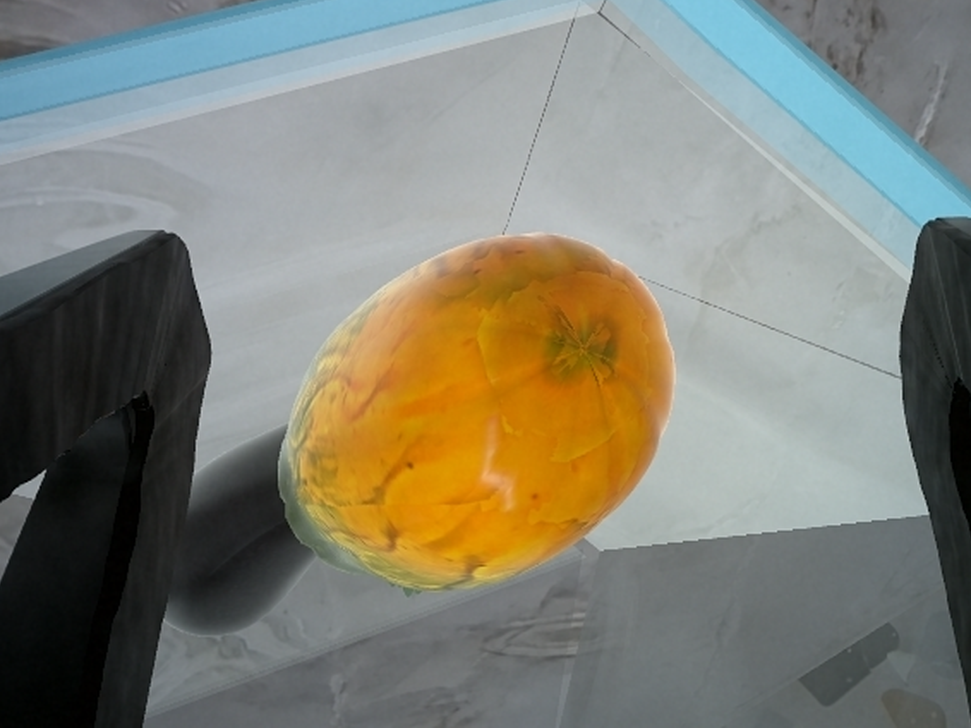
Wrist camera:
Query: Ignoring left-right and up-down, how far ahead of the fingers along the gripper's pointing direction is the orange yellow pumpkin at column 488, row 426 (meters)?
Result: 0.026 meters
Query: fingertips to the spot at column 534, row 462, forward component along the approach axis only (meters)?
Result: 0.024 meters
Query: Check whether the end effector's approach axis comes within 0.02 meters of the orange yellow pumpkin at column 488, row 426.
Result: no
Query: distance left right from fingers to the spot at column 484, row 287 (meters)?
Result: 0.009 meters to the left
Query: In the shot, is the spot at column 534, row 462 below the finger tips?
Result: yes
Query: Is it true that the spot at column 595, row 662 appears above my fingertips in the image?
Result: no
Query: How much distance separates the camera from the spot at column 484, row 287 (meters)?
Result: 0.146 meters
